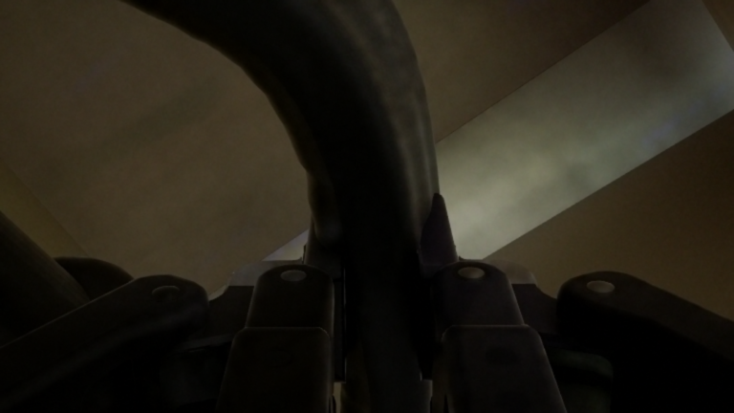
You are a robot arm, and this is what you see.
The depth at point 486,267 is 5.0 inches.
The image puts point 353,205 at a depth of 5.2 inches.
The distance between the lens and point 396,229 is 5.3 inches.
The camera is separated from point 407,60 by 6.0 inches.
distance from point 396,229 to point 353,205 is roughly 0.3 inches
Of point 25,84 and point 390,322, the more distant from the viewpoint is point 25,84.
